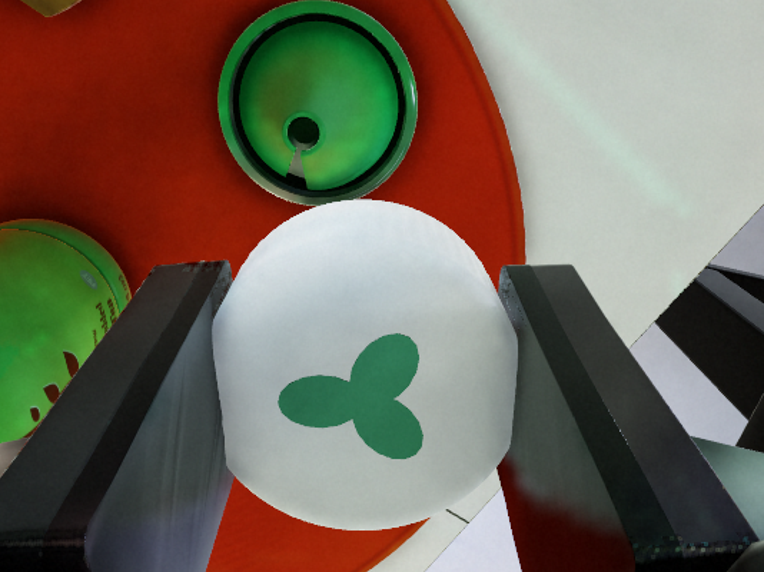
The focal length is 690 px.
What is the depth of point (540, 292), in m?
0.061
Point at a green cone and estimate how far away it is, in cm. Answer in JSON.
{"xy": [351, 127], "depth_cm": 20.3}
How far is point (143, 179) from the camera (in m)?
0.258
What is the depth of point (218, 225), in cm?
26.5
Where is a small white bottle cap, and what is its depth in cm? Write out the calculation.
Location: (341, 398)
Edges: (364, 200), (364, 530)
Span in the image = 530 - 200 = 330 px
Real span ≈ 3.2 cm
Depth = focal length · real span / span in the image = 690 · 3.2 / 330 = 6.7 cm
